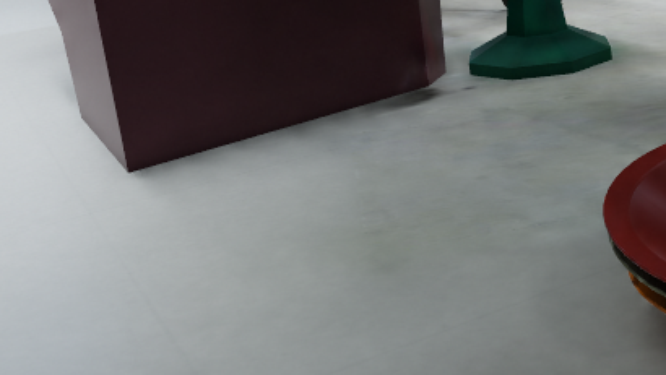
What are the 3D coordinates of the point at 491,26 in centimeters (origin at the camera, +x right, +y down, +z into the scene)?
(17.3, -17.7, 110.9)

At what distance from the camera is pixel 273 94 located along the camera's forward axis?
2.650ft

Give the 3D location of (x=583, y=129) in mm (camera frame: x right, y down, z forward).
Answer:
(172, -39, 690)

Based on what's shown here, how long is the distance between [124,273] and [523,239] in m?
0.215

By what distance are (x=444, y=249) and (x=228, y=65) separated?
31.0 cm

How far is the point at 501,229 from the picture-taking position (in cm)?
54.3

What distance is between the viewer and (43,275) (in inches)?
23.61

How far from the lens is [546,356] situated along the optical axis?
1.342 ft

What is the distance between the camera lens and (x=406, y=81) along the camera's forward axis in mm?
868

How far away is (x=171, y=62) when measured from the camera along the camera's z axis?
2.493 ft

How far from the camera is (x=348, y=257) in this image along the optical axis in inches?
21.46

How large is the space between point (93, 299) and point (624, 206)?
27.7cm

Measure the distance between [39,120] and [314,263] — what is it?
520 millimetres

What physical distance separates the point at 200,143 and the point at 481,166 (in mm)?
237

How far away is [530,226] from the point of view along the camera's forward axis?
0.540m

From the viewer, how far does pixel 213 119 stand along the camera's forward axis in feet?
2.586

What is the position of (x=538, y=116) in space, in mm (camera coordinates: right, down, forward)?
(150, -52, 739)
